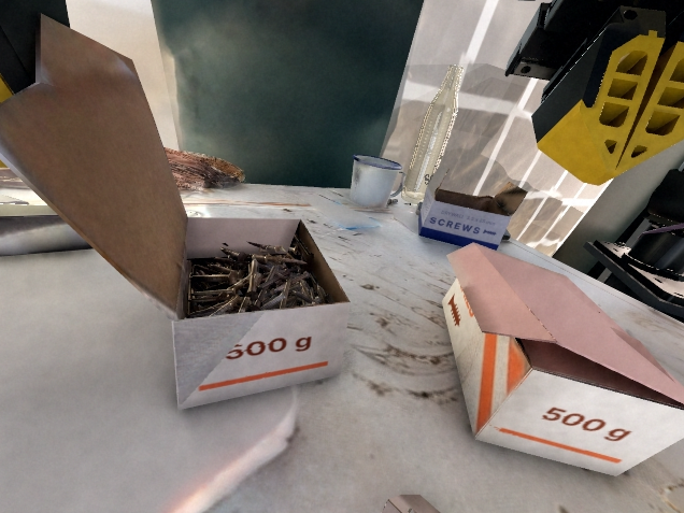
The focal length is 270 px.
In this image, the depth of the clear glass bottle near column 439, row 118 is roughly 48.2 cm.
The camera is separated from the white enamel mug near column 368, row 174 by 45.0 cm.
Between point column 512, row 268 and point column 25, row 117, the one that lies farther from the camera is point column 512, row 268.
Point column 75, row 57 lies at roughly 9.0 cm from the camera.
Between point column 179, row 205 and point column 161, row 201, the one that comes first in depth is point column 161, row 201.
